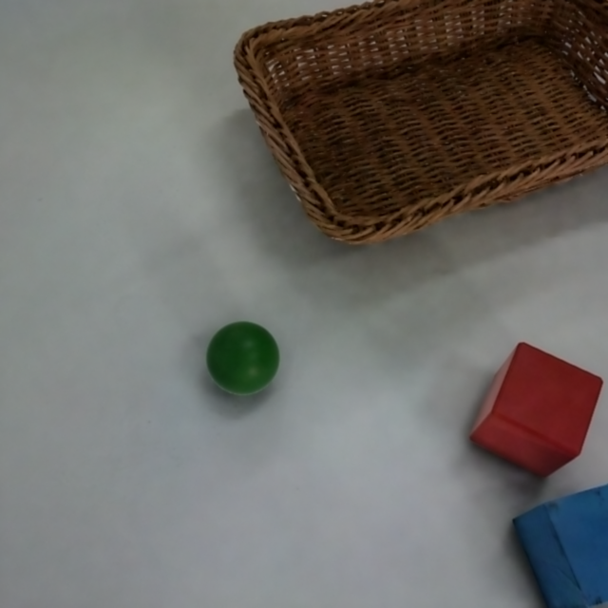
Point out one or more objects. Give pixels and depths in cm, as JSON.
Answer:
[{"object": "red cube", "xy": [537, 399], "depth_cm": 34.5}, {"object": "green ball", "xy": [245, 370], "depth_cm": 36.1}, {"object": "brown wicker basket", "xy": [285, 144], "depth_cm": 40.5}]

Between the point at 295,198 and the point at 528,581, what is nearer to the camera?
the point at 528,581

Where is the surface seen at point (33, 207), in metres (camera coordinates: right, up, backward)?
(-0.194, 0.069, -0.458)

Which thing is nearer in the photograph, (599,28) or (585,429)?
(585,429)

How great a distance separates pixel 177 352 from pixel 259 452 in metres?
0.08

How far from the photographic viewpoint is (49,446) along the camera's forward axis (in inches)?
14.83

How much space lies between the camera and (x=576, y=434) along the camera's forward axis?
336 millimetres

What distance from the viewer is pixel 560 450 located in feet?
1.10

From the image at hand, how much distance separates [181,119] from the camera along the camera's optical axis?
1.645ft

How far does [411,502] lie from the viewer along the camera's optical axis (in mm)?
367

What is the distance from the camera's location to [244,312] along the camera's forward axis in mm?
422

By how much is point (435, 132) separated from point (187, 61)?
216mm

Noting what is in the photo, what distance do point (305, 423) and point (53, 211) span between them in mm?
238

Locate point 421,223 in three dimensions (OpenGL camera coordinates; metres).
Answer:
(0.071, 0.049, -0.386)

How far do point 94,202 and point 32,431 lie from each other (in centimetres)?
17.0

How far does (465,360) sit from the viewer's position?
0.41m

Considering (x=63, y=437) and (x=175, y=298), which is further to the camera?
(x=175, y=298)

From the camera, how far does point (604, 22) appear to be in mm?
485
